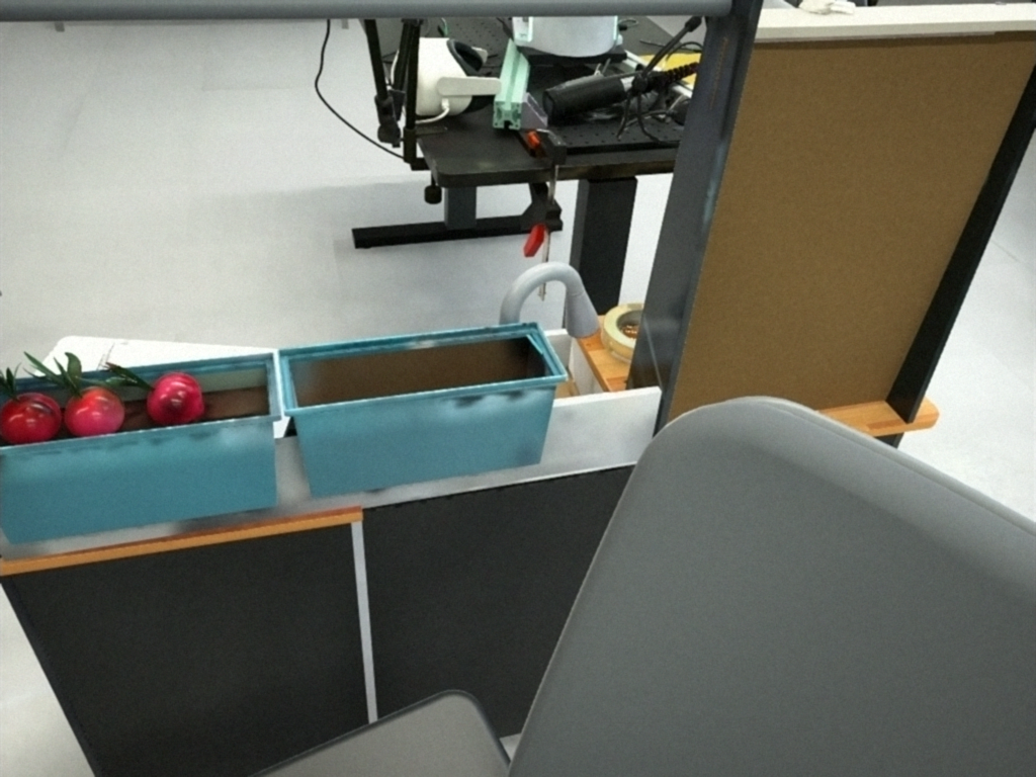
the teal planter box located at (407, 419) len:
242 millimeters
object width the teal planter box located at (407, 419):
145 millimeters
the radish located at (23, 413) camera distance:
733 millimeters
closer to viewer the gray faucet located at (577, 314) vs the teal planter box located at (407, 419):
the teal planter box
